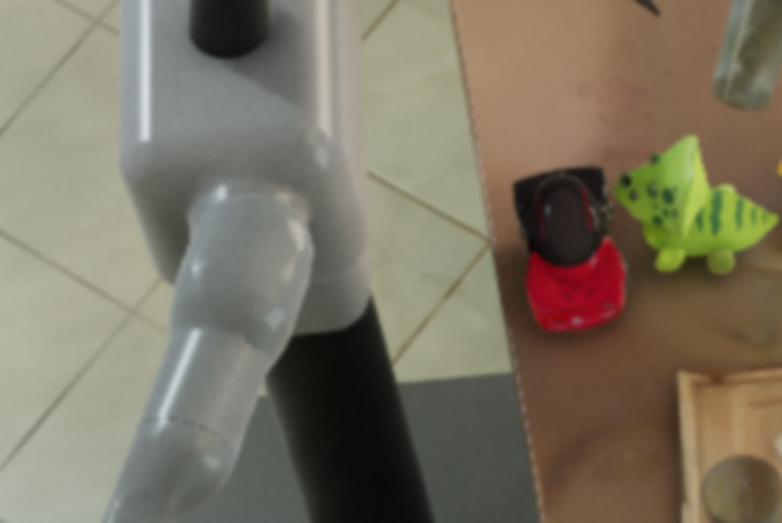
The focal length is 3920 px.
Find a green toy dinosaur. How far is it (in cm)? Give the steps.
Position in the image: (677, 218)
Edges: (641, 166), (733, 258)
Apparent size = √((733 - 641)² + (258 - 166)²) = 130 px
Actual size ≈ 12.4 cm
Depth = focal length · actual size / apparent size = 3920 · 12.4 / 130 = 373.9 cm
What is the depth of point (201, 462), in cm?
325.4
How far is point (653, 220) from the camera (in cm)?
368.2
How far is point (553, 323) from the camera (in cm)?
372.3
